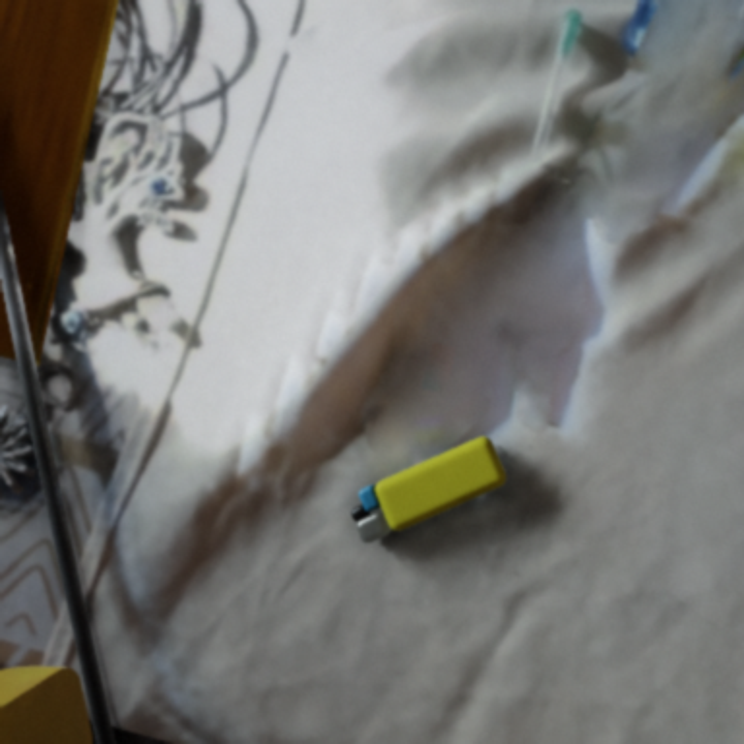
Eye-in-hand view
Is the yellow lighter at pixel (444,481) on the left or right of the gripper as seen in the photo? left
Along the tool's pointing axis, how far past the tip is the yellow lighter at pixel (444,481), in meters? 0.223 meters
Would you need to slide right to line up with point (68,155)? no
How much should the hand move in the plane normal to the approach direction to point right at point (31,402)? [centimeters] 19.4 centimeters left; 7.7 centimeters down
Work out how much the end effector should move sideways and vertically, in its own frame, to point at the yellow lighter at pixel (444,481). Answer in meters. 0.032 meters left; 0.104 meters down
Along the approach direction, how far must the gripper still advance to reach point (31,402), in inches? 9.1 inches
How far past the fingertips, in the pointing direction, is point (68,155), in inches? 11.1 inches
